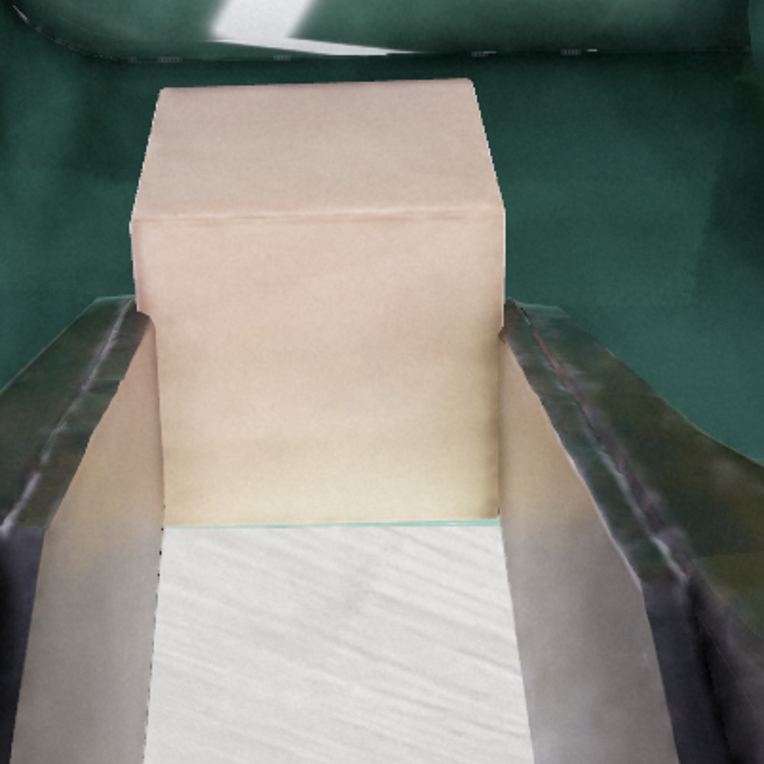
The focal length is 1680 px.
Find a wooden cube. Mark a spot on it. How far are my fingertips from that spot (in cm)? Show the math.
Where the fingertips would meet: pixel (319, 280), depth ~ 14.2 cm
Wooden cube: pixel (257, 267), depth ~ 13.4 cm
Ahead = object depth - fingertip depth = 13.4 - 14.2 = -0.8 cm
Right of the fingertips ~ -0.5 cm
Down from the fingertips ~ -0.1 cm
Distance = sqrt(ahead**2 + right**2 + down**2) = sqrt((-0.8)**2 + (-0.5)**2 + (-0.1)**2) = 0.9 cm
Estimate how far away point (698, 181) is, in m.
0.214
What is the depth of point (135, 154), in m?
0.222
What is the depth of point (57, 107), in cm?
22.7
